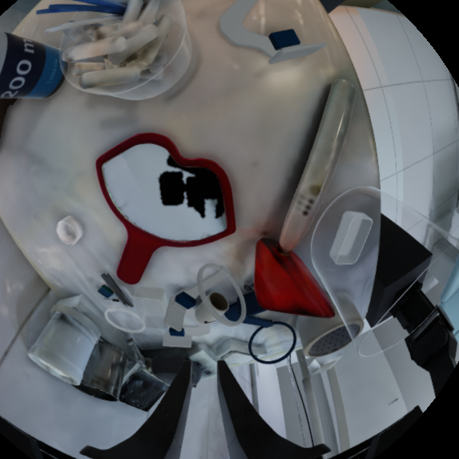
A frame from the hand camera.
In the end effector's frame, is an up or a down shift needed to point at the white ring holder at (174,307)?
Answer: To aim directly at the white ring holder at (174,307), the end effector must shift, in its own frame, down.
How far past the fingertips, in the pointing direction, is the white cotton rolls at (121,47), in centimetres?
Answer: The axial distance from the jaws to the white cotton rolls at (121,47) is 1.7 centimetres.
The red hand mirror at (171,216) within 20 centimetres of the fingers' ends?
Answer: Yes
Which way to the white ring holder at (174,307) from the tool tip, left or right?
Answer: With the gripper as reference, the white ring holder at (174,307) sits to the left.
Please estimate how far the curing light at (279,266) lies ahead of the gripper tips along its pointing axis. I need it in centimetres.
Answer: The forward offset of the curing light at (279,266) from the gripper's fingertips along the tool axis is 5.7 centimetres.
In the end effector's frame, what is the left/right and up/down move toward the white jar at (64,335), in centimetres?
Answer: Aligning the claw with the white jar at (64,335) in the gripper frame takes 17.4 centimetres to the left and 7.7 centimetres down.
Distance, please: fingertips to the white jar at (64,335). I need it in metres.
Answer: The white jar at (64,335) lies roughly 0.201 metres from the fingertips.
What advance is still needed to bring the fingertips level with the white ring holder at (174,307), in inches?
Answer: For the fingertips to be even with the white ring holder at (174,307), the arm must advance 4.0 inches.
